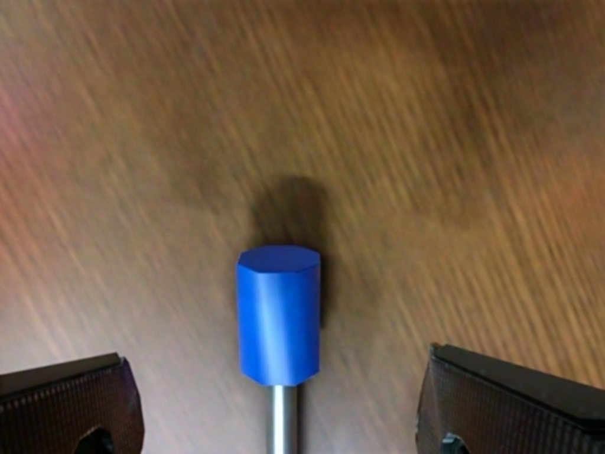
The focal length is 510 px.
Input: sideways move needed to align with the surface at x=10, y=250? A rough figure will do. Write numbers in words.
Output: left by six centimetres
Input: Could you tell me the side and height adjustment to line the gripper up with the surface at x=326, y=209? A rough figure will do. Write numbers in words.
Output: right by one centimetre / up by two centimetres
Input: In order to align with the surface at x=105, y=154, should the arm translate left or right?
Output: left
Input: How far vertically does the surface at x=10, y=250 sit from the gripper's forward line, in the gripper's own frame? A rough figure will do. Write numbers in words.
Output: up by one centimetre
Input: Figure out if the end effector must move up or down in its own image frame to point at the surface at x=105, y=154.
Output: up
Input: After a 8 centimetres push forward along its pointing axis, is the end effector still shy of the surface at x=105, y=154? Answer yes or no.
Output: no
